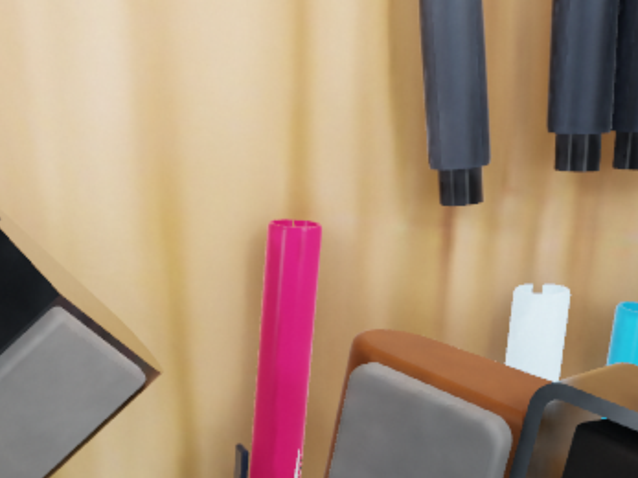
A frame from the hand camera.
Query: Tell me if pixel (x=596, y=431) is beyond 7.6 cm from the camera. Return a boolean.
Result: True
Query: Determine whether pixel (x=539, y=296) is positioned farther from the camera than pixel (x=138, y=361). Return a boolean.
Result: True
Query: Give me the range from the camera to the dark grey pen grip at (x=440, y=65).
Result: 14.6 cm.
Query: Say the depth of pixel (x=274, y=337).
Result: 15.5 cm.
Query: Give me the range from the camera to pixel (x=366, y=390).
Result: 12.0 cm.
Query: How far does the camera sit from pixel (x=412, y=399)?
Result: 11.5 cm.
Query: how far between the dark grey pen grip at (x=440, y=65) and pixel (x=539, y=296)
Result: 4.2 cm.
